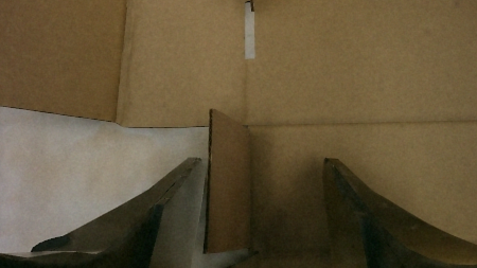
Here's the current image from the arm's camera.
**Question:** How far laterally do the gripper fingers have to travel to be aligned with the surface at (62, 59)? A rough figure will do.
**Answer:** left 8 centimeters

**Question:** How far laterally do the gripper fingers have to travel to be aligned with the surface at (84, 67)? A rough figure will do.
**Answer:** left 7 centimeters

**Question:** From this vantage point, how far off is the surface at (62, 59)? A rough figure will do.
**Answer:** 16 centimeters

